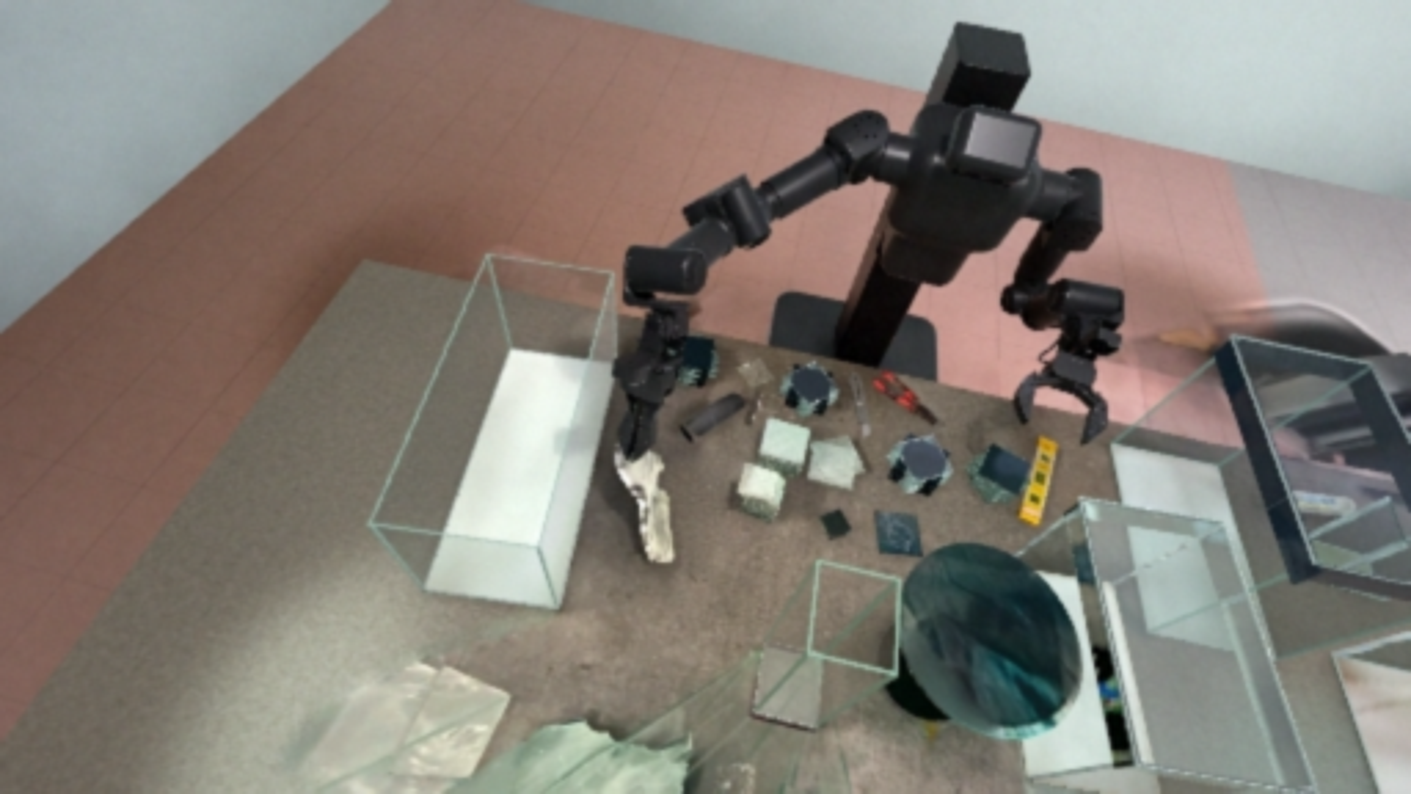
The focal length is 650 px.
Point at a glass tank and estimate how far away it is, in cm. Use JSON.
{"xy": [500, 425], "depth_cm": 138.6}
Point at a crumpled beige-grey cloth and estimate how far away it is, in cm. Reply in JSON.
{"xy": [651, 516], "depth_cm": 122.9}
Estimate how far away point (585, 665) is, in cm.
113.7
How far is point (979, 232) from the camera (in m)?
1.37
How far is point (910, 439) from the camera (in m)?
1.40
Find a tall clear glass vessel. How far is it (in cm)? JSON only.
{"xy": [806, 646], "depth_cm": 78.9}
